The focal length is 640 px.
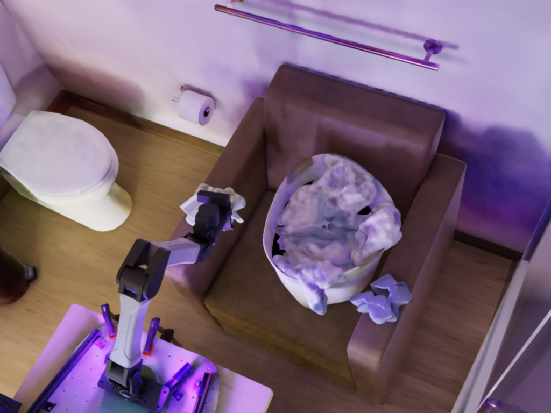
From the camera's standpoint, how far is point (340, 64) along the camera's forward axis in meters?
1.986

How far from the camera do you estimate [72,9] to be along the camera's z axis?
247.8 centimetres

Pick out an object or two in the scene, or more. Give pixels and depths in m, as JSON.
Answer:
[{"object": "crumpled towel", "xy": [312, 243], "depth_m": 1.893}, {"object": "toilet paper roll", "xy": [195, 111], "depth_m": 2.492}, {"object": "crumpled blue rag", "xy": [380, 308], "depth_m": 1.749}, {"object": "long thin bar", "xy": [432, 49], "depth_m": 1.713}]

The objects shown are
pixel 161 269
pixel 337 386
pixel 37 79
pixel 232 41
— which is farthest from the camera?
pixel 37 79

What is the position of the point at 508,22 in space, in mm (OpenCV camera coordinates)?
(561, -444, 1540)

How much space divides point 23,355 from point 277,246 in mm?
1362

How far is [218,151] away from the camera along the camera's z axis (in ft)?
9.753

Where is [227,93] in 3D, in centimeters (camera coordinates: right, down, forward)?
(-18.4, -43.8, 247.1)

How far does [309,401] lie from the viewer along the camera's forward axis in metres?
2.416

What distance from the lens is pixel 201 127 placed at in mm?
2847

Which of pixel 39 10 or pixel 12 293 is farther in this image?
pixel 12 293

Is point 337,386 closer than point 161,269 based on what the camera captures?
No

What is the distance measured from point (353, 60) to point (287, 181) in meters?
0.418

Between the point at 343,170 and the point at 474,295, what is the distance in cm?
91.3

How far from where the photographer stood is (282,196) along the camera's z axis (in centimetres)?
199.0

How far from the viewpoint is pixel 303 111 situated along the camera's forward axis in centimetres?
203.2

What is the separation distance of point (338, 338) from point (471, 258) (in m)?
0.821

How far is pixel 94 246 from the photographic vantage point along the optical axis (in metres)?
2.896
